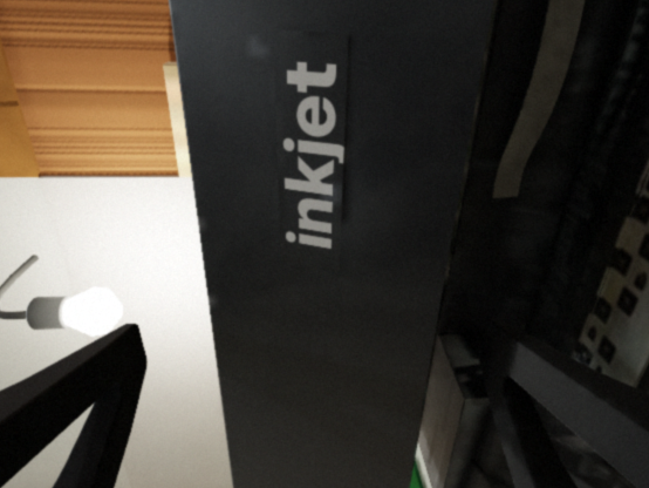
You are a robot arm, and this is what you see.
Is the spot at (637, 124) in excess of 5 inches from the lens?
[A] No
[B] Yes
[B]
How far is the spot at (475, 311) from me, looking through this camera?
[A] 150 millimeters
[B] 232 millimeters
[B]
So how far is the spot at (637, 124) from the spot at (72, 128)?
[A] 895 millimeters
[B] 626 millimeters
[B]
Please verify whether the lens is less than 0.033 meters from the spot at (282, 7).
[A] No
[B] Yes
[A]
